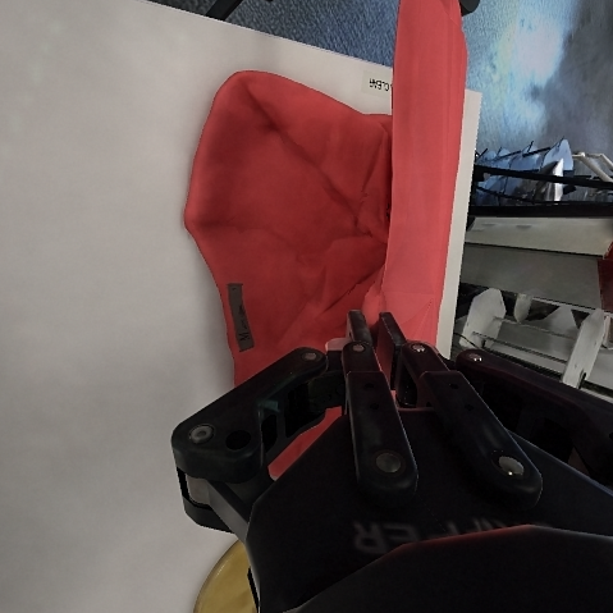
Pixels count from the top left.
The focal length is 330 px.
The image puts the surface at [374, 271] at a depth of 36.2 cm.
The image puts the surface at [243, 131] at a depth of 24.8 cm.
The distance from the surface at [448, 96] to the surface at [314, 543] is 22.8 cm.
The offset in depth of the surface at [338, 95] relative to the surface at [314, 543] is 23.4 cm.
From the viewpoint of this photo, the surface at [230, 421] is 8.7 cm away.
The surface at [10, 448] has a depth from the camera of 21.7 cm.
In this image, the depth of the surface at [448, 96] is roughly 19.4 cm.
